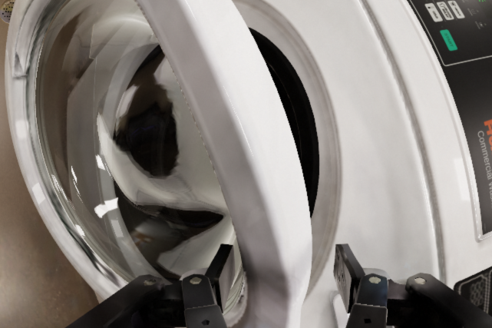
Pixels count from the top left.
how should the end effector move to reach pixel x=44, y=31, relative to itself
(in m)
0.293 m to the left; 0.206 m up; 0.045 m forward

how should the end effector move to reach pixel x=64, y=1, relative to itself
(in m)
0.231 m to the left; 0.218 m up; 0.025 m forward

